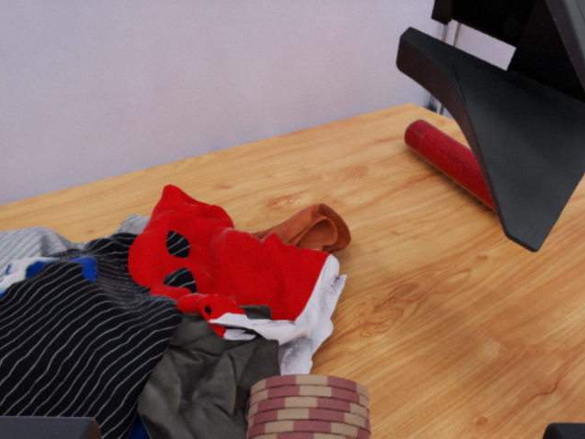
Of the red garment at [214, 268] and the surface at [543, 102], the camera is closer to the surface at [543, 102].
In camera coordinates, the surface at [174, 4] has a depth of 52.6 centimeters.
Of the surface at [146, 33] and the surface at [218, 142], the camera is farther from the surface at [218, 142].
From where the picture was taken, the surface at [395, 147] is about 66.0 centimeters away.
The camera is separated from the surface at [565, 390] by 33.2 centimeters.
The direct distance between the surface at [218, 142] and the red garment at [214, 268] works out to 28.3 centimeters.
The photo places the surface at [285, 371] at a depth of 31.6 centimeters.
